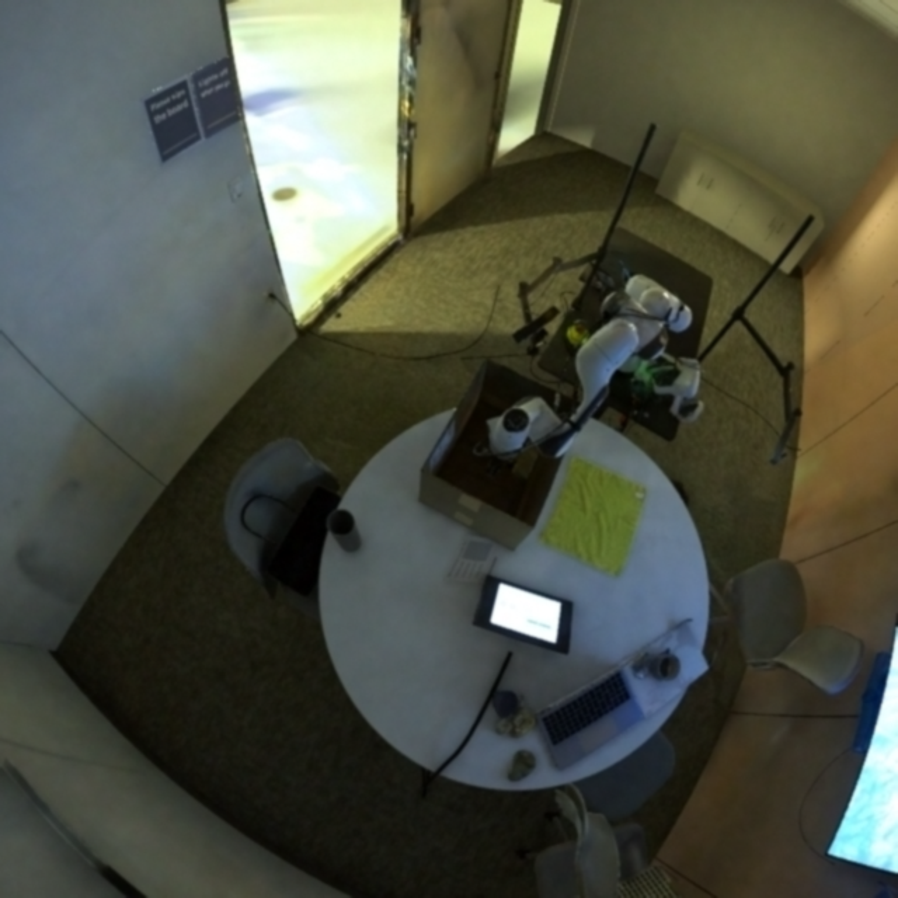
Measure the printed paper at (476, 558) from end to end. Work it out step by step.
True size ≈ 15.7 cm
Endpoints: (465, 582), (486, 538)
Size in the image = √((486 - 465)² + (582 - 538)²) = 49 px
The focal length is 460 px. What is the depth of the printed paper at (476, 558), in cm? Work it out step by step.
Distance from the camera = focal length · true size / size in the image = 460 · 15.7 / 49 = 147.4 cm
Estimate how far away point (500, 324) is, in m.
2.774
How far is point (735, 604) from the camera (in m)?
1.622
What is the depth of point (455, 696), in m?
1.229
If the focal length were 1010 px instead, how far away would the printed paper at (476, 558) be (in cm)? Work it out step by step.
Distance from the camera = focal length · true size / size in the image = 1010 · 15.7 / 49 = 323.6 cm
